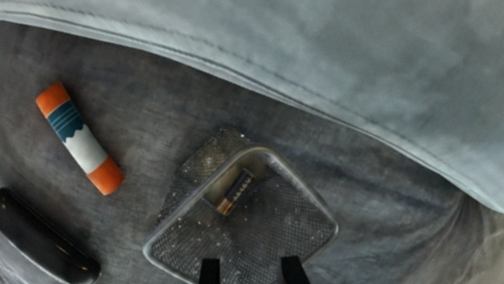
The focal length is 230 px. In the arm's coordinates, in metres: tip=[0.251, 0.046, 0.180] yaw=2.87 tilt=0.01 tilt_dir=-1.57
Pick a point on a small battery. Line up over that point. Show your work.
Small battery: at (236, 194)
Going straight down, the gripper lands at: (236, 178)
Offset right in the picture ≈ 0.000 m
Offset up in the picture ≈ -0.015 m
Picture right, in the arm's axes = (cos(yaw), sin(yaw)) = (cos(2.87), sin(2.87)) = (-0.963, 0.268)
Picture up, in the arm's axes = (-sin(yaw), cos(yaw)) = (-0.268, -0.963)
Move = offset right × picture right + offset up × picture up = 0.000 × (-0.963, 0.268) + (-0.015) × (-0.268, -0.963) = (0.004, 0.014) m
Target = tip + move = (0.251, 0.046) + (0.004, 0.014) = (0.255, 0.060) m
Length of the move = √(0.004² + 0.014²) = 0.015 m
Already lined up (within 0.02 m)? 0.015 < 0.02, so yes
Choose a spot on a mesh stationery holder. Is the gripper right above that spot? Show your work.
Mesh stationery holder: at (213, 182)
Going straight down, the gripper lands at: (236, 178)
Offset right in the picture ≈ -0.015 m
Offset up in the picture ≈ 0.032 m
Picture right, in the arm's axes = (cos(yaw), sin(yaw)) = (cos(2.87), sin(2.87)) = (-0.963, 0.268)
Picture up, in the arm's axes = (-sin(yaw), cos(yaw)) = (-0.268, -0.963)
Move = offset right × picture right + offset up × picture up = -0.015 × (-0.963, 0.268) + 0.032 × (-0.268, -0.963) = (0.006, -0.035) m
Target = tip + move = (0.251, 0.046) + (0.006, -0.035) = (0.257, 0.011) m
Length of the move = √(0.006² + (-0.035)²) = 0.036 m
Lined up (within 0.02 m)? 0.036 ≥ 0.02, so no
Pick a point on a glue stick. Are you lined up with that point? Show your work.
Glue stick: at (77, 135)
Going straight down, the gripper lands at: (236, 178)
Offset right in the picture ≈ -0.130 m
Offset up in the picture ≈ 0.047 m
Picture right, in the arm's axes = (cos(yaw), sin(yaw)) = (cos(2.87), sin(2.87)) = (-0.963, 0.268)
Picture up, in the arm's axes = (-sin(yaw), cos(yaw)) = (-0.268, -0.963)
Move = offset right × picture right + offset up × picture up = -0.130 × (-0.963, 0.268) + 0.047 × (-0.268, -0.963) = (0.113, -0.080) m
Target = tip + move = (0.251, 0.046) + (0.113, -0.080) = (0.364, -0.034) m
Length of the move = √(0.113² + (-0.080)²) = 0.138 m
Lined up (within 0.02 m)? 0.138 ≥ 0.02, so no
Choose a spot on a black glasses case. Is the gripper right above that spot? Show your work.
Black glasses case: at (79, 264)
Going straight down, the gripper lands at: (236, 178)
Offset right in the picture ≈ -0.173 m
Offset up in the picture ≈ -0.099 m
Picture right, in the arm's axes = (cos(yaw), sin(yaw)) = (cos(2.87), sin(2.87)) = (-0.963, 0.268)
Picture up, in the arm's axes = (-sin(yaw), cos(yaw)) = (-0.268, -0.963)
Move = offset right × picture right + offset up × picture up = -0.173 × (-0.963, 0.268) + (-0.099) × (-0.268, -0.963) = (0.193, 0.049) m
Target = tip + move = (0.251, 0.046) + (0.193, 0.049) = (0.444, 0.095) m
Length of the move = √(0.193² + 0.049²) = 0.199 m
Lined up (within 0.02 m)? 0.199 ≥ 0.02, so no
